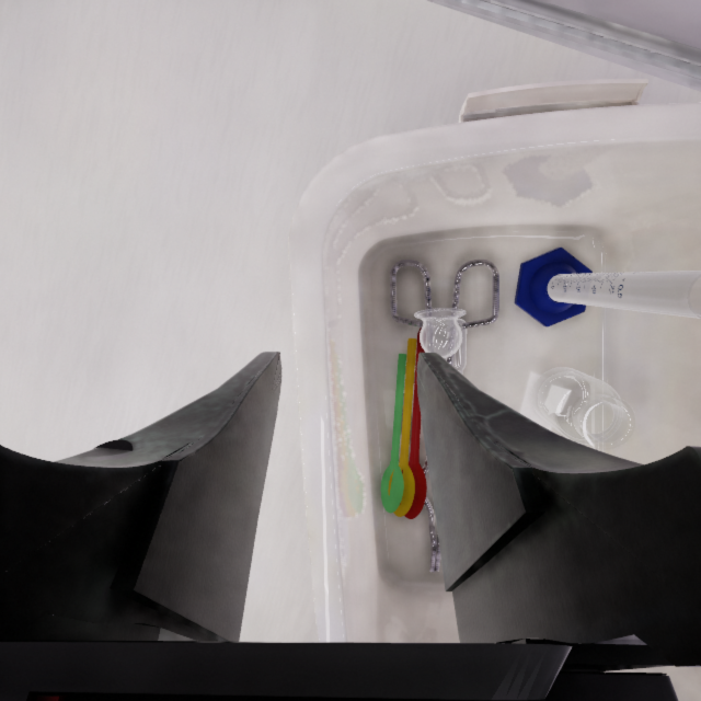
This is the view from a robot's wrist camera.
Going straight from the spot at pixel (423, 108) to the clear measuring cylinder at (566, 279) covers 6.2in.
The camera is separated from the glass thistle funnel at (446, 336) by 12.8in.
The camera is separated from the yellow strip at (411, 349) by 14.4in.
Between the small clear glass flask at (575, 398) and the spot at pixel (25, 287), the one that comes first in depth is the small clear glass flask at (575, 398).
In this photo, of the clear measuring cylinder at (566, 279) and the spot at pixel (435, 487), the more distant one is the clear measuring cylinder at (566, 279).
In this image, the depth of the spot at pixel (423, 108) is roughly 13.6in.
